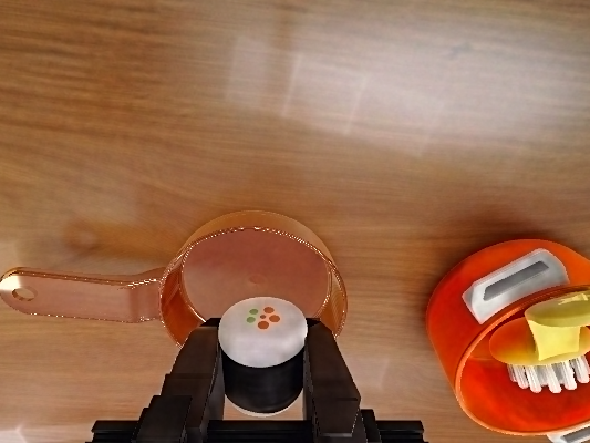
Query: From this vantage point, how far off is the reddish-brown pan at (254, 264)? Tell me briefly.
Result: It's about 16.8 centimeters away.
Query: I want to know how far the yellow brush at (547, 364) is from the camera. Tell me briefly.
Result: It's roughly 15.7 centimeters from the lens.
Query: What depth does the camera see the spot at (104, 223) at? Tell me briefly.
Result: Maybe 15.9 centimeters.
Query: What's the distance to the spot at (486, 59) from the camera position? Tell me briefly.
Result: Depth: 13.5 centimeters.
